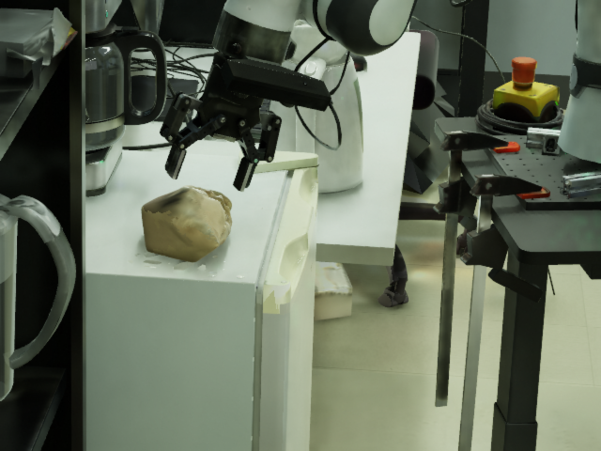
Q1. What's the range from the camera to the pitcher at (7,294)? Use a full sentence.
A1. Measured from the camera, the pitcher at (7,294) is 2.38 m away.

Q2. depth of the crumpled brown paper bag at (200,210)
Use a full sentence.
A2. The camera sees the crumpled brown paper bag at (200,210) at a depth of 2.53 m.

Q3. As seen in the photo, which lies farther from the camera: pixel (35,204) or pixel (367,68)? Use a full sentence.
A3. Between pixel (35,204) and pixel (367,68), the greater distance from the camera belongs to pixel (367,68).

Q4. Now find how far the pitcher at (7,294) is from the crumpled brown paper bag at (200,210). Use a full sentence.
A4. Measured point to point, the crumpled brown paper bag at (200,210) and the pitcher at (7,294) are 0.29 m apart.

Q5. distance from camera to pixel (243,148)? Use a full sentence.
A5. Pixel (243,148) sits 2.52 m from the camera.

Q6. distance from the white mini fridge at (282,307) to pixel (35,204)? Use a full sentence.
A6. The white mini fridge at (282,307) and pixel (35,204) are 0.34 m apart.

Q7. Is the white mini fridge at (282,307) less than 5 m away from where the picture was taken?
A7. Yes

